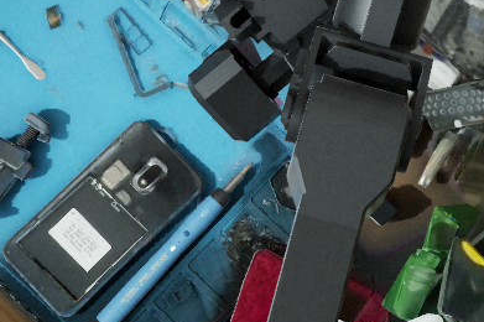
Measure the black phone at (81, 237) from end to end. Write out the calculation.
True size ~ 14.5 cm
Opposite edges: (31, 286), (174, 149)
Size in the image = sqrt((174 - 31)**2 + (286 - 149)**2) = 198 px
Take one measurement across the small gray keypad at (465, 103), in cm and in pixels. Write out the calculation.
True size ~ 3.1 cm
Opposite edges: (462, 84), (470, 125)
Size in the image = sqrt((470 - 462)**2 + (125 - 84)**2) = 42 px
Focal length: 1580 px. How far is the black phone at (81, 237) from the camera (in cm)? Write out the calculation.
Depth = focal length * true size / size in the image = 1580 * 14.5 / 198 = 115.7 cm
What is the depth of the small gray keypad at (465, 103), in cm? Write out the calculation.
Depth = focal length * true size / size in the image = 1580 * 3.1 / 42 = 116.6 cm
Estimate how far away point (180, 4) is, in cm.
119.0
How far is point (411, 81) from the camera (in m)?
0.973
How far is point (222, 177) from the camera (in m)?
1.191
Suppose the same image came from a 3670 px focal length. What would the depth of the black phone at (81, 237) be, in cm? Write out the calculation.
Depth = focal length * true size / size in the image = 3670 * 14.5 / 198 = 268.8 cm
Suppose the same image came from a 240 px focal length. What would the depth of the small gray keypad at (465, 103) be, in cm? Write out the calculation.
Depth = focal length * true size / size in the image = 240 * 3.1 / 42 = 17.7 cm
